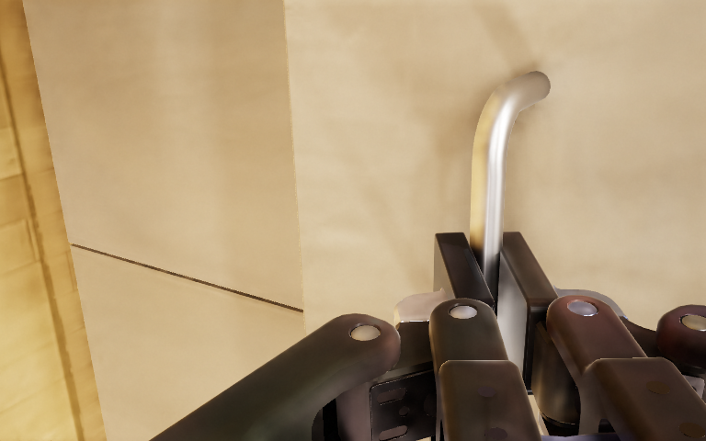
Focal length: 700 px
Find the depth of the surface at column 645, row 269. Give it in cm. No need to be exact. Answer: It's 17 centimeters away.
How much is the distance from the surface at column 629, row 429 to the surface at column 472, row 397, in cm? No need to be exact. Answer: approx 2 centimeters
Is it the surface at column 472, row 397 or the surface at column 111, row 389 that's farther from the camera? Answer: That's the surface at column 111, row 389.
Compared to the surface at column 511, row 54, how much farther from the lens is the surface at column 299, row 299, in cm? No need to be exact. Answer: The surface at column 299, row 299 is farther by 46 centimeters.
Which is farther from the spot the photo was taken from, the surface at column 629, row 429 or the surface at column 74, row 124? Answer: I think the surface at column 74, row 124.
what's the real distance the surface at column 111, row 389 to the surface at column 74, row 124
Give it in cm. No need to be exact. Answer: Straight line: 33 centimeters.
how far away is the surface at column 299, row 299 from the surface at column 645, row 269
Give it in cm. No need to be exact. Answer: 48 centimeters or so.
